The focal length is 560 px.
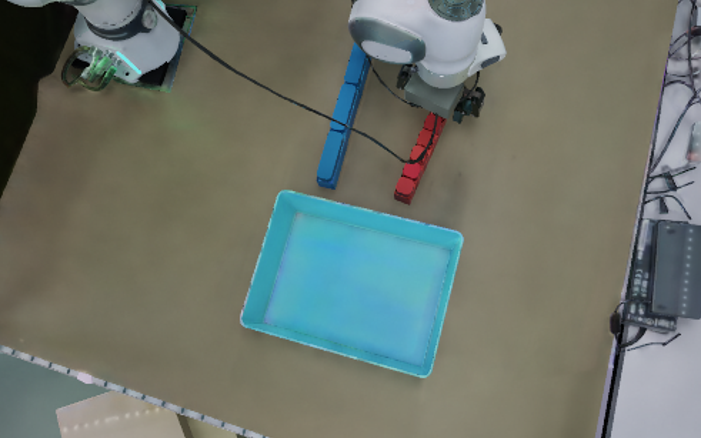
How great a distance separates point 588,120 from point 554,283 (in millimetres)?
313

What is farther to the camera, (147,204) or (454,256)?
(147,204)

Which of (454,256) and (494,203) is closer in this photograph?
(454,256)

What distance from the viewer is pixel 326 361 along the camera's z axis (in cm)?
99.7

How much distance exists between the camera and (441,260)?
101.5cm

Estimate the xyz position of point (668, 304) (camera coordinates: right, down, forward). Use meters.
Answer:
(0.541, 0.146, 0.957)

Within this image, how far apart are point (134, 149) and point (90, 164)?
96mm

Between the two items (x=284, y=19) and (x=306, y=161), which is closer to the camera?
(x=306, y=161)

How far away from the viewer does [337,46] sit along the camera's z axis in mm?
1139

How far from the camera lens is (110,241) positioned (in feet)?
3.584

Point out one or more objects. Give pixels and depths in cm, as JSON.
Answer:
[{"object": "dark rectangular slab", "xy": [640, 261], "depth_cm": 99.3}, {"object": "light blue open box", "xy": [337, 284], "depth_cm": 102.4}, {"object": "dark grey box", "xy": [673, 278], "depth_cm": 96.6}, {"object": "blue block", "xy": [326, 180], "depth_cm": 102.5}]

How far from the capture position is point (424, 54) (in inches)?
30.17

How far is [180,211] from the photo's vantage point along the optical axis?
1092 millimetres

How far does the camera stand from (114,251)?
1.087 m

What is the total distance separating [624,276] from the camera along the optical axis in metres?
0.979

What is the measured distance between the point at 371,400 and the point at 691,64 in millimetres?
897

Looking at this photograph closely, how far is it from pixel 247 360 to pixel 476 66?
0.632 metres

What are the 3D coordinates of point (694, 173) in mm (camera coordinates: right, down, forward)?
(649, -86, 1066)
